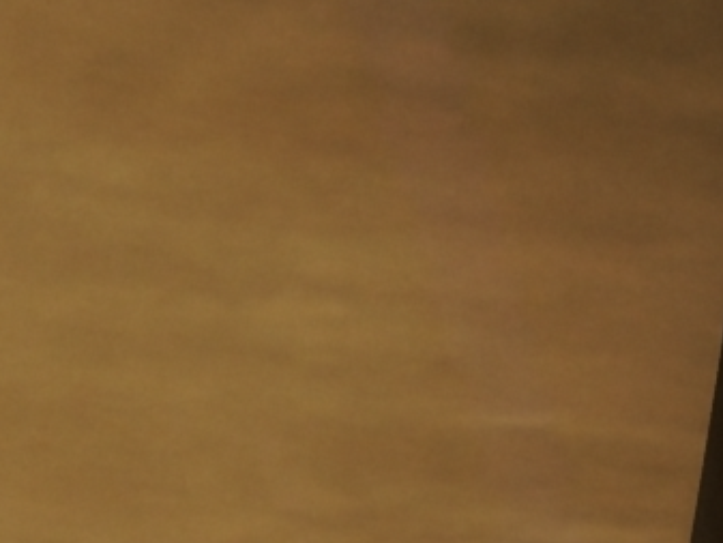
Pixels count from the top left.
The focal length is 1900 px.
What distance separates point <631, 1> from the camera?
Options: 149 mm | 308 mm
149 mm
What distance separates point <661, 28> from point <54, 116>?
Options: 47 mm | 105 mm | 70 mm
47 mm
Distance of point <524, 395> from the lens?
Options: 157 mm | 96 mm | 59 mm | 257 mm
157 mm
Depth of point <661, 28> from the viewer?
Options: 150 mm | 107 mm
150 mm
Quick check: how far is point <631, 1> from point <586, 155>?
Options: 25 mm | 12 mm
12 mm
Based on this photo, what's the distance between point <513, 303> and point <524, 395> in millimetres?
8 mm
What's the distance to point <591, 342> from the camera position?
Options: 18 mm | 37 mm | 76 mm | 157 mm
157 mm
